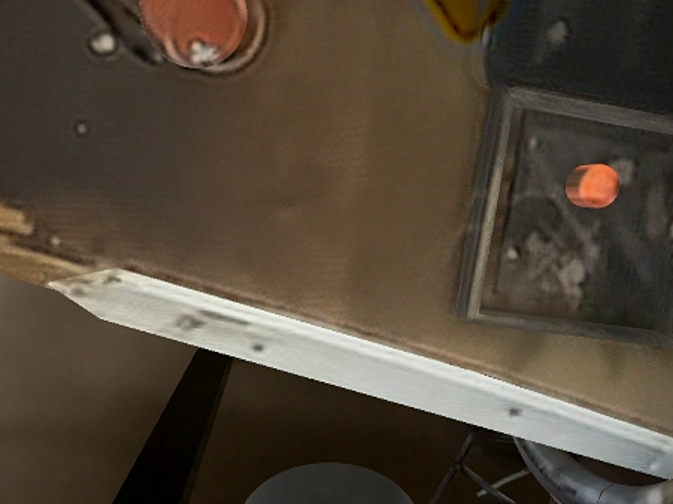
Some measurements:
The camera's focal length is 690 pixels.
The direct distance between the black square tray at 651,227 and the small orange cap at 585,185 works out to 3.2 cm.
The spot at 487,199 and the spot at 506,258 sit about 2.4 cm from each other.
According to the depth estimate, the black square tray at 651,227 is 22.2 cm from the camera.
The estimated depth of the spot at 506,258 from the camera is 21.7 cm.
